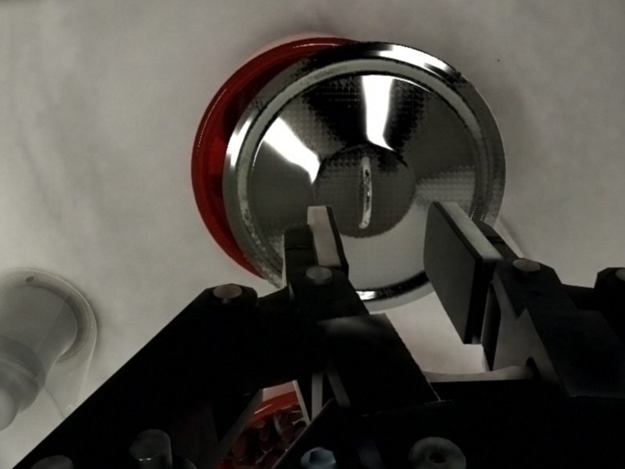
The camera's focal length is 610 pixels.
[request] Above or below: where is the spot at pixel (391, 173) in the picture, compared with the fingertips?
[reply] Above
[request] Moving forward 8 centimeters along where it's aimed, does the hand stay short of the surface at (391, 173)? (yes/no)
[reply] No
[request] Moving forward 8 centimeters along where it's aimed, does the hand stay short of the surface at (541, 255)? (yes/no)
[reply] Yes
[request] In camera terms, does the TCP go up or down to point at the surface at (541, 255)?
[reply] Down
